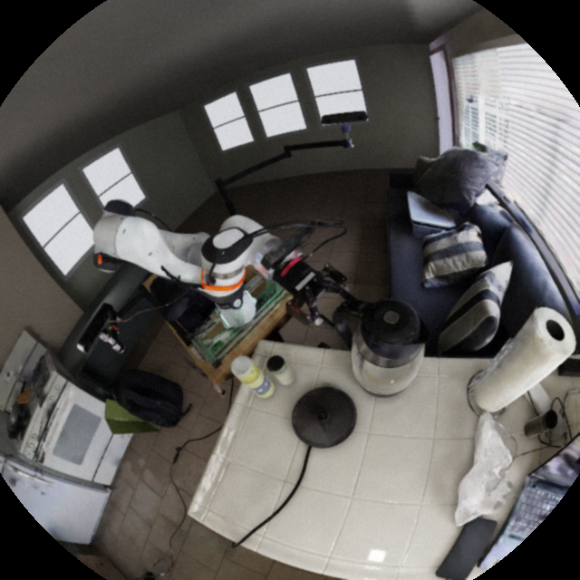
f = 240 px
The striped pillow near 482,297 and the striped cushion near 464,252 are 49.5cm apart.
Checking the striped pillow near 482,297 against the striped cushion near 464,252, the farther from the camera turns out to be the striped cushion.
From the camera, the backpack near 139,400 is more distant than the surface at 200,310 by 26.3cm.
